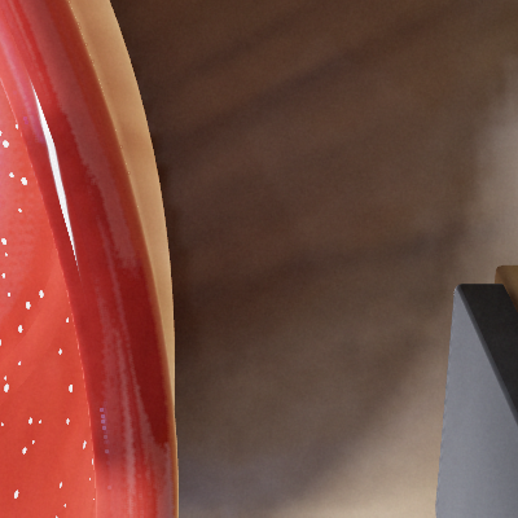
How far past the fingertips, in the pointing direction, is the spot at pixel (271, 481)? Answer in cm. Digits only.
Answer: 4.9
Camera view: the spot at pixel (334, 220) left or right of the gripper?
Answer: right
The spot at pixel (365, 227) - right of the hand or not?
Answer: yes
